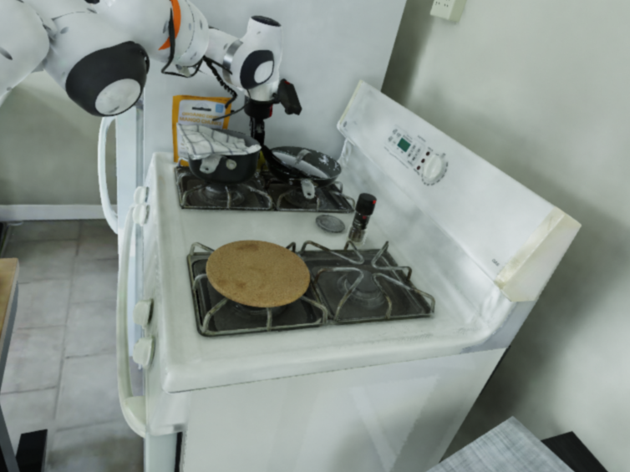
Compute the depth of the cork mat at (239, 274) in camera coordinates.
The depth is 71.8 cm.
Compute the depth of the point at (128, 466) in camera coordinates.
Looks like 133.2 cm.
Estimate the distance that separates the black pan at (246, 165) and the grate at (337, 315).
My estimate is 44.6 cm.
